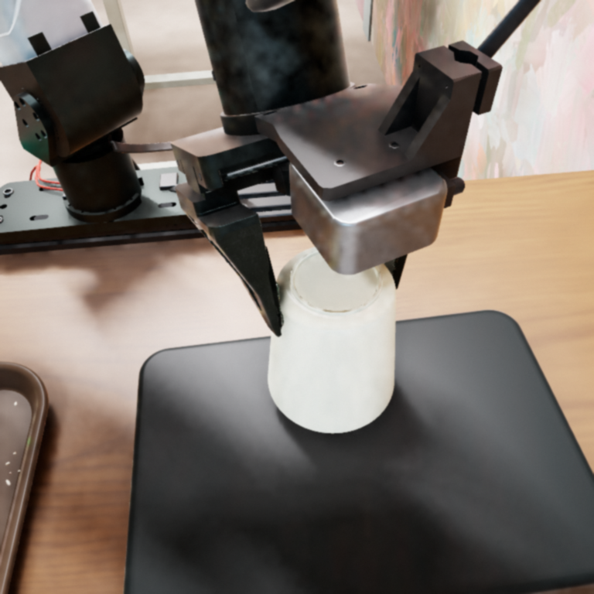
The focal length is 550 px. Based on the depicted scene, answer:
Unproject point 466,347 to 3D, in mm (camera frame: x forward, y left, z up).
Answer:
(353, -110, -33)

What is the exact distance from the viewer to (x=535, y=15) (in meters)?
0.91

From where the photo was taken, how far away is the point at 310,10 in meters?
0.20

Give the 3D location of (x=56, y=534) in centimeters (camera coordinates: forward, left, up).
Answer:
(32.9, 14.5, -14.4)

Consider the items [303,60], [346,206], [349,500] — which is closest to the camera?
[346,206]

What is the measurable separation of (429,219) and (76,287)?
1.200ft

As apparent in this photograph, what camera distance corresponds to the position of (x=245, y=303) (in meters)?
0.44

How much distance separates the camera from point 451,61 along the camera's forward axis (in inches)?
6.37

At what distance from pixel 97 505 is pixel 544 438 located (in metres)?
0.27

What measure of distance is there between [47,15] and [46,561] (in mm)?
334

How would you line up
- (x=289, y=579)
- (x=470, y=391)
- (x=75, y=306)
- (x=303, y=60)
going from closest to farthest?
(x=303, y=60)
(x=289, y=579)
(x=470, y=391)
(x=75, y=306)

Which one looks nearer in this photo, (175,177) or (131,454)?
(131,454)

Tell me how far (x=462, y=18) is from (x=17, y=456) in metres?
1.31

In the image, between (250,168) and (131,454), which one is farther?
(131,454)

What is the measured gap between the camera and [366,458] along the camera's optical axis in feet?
1.01

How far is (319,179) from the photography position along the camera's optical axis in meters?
0.17

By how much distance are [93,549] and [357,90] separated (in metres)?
0.29

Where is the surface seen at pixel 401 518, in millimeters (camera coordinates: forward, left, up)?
(285, -54, -116)

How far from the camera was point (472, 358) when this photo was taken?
0.35 meters

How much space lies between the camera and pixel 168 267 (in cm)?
47.2

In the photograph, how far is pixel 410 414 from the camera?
32.3 centimetres

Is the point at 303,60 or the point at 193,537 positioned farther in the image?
the point at 193,537

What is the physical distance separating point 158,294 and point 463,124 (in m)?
0.33
